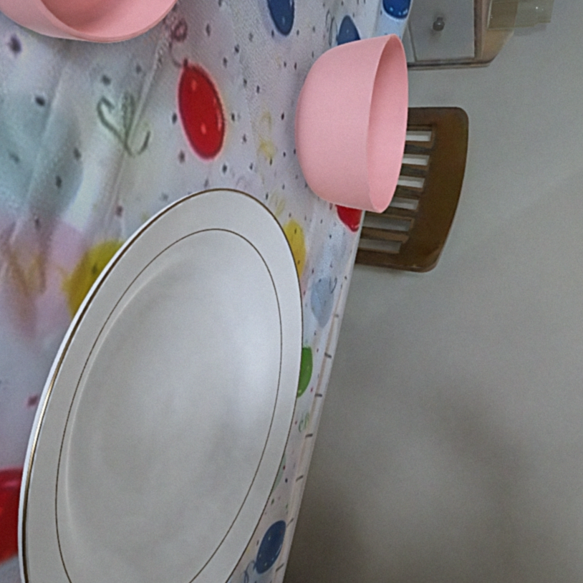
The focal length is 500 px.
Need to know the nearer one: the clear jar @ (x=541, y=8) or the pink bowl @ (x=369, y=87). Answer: Should be the pink bowl.
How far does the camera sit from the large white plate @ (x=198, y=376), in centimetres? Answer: It's 24.6 cm away.
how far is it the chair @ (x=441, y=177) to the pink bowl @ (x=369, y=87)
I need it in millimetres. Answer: ~860 mm
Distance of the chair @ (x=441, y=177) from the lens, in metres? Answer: Approximately 1.087 m.
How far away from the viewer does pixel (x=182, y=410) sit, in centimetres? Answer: The camera is 23.6 cm from pixel (x=182, y=410).
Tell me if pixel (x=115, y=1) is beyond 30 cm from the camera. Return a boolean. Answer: False
